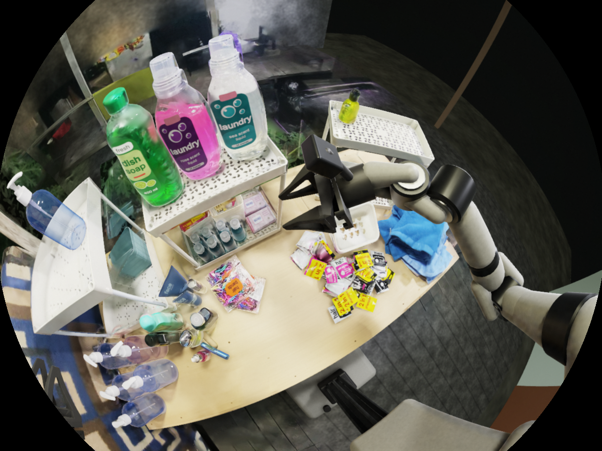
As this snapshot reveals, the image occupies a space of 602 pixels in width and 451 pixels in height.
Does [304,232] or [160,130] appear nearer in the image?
[160,130]

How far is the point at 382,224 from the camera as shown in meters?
0.599

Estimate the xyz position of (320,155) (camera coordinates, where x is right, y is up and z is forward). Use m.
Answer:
(0.020, 0.073, 0.209)

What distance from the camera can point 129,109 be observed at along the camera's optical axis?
179 mm

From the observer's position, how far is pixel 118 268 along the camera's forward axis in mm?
446

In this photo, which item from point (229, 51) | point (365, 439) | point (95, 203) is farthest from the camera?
point (95, 203)

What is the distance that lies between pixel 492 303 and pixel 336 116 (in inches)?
23.14

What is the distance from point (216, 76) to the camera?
23.3 cm

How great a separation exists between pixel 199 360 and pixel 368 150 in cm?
65.1

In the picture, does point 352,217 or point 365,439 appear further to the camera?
point 352,217

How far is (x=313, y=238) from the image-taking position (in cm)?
58.4

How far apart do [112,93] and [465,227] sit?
1.651 feet

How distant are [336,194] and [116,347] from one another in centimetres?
50.7

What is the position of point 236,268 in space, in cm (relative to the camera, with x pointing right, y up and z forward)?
(-17.4, -11.5, 54.2)

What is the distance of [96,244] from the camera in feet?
0.830

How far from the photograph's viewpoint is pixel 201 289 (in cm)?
47.8

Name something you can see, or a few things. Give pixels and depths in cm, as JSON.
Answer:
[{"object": "white corner shelf", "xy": [76, 287], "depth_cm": 22.3}, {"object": "mint green bottle", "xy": [158, 322], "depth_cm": 36.3}, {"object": "pink detergent bottle", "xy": [203, 152], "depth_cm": 32.2}, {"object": "green dish soap bottle", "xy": [149, 171], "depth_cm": 26.1}]

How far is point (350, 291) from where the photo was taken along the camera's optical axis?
21.76 inches
